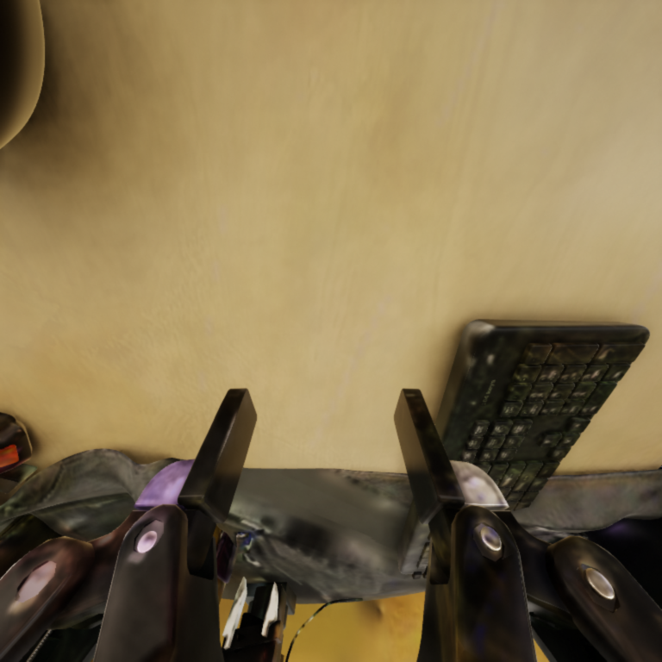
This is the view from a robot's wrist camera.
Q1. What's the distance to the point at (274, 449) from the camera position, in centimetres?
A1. 26.7 cm

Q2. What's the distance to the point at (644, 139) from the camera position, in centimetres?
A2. 13.4 cm

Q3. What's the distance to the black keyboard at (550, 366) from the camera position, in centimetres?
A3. 17.3 cm

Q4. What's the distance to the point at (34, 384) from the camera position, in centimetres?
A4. 23.3 cm

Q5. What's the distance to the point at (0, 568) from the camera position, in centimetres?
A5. 31.2 cm

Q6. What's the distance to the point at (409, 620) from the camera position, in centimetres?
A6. 87.1 cm

